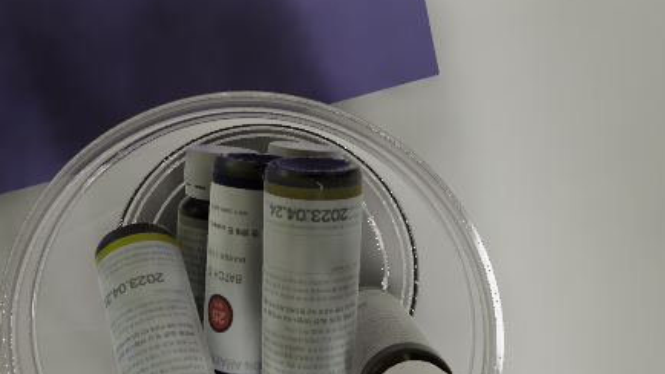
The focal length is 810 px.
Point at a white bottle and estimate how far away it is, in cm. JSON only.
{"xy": [173, 354], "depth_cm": 20.6}
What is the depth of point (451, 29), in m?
0.238
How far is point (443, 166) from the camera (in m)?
0.248
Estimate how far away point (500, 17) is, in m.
0.237
